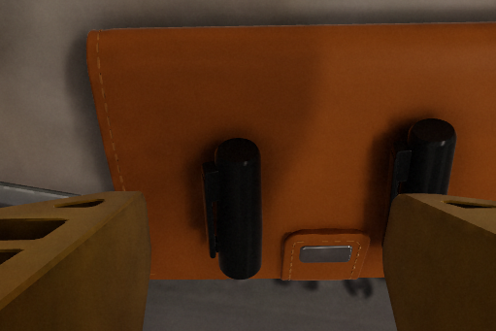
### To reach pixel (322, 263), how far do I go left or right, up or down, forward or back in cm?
1.9 to the right, 4.2 down and 4.3 forward

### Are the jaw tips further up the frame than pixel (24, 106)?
no

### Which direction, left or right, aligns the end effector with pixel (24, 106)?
left

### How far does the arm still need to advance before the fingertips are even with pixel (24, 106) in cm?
4.9

